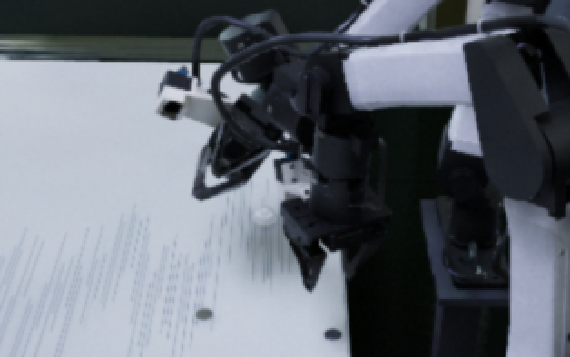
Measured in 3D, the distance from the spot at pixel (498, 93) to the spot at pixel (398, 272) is 1.3 meters.
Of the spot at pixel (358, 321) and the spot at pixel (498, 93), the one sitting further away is the spot at pixel (358, 321).
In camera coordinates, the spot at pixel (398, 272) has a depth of 2.1 meters.
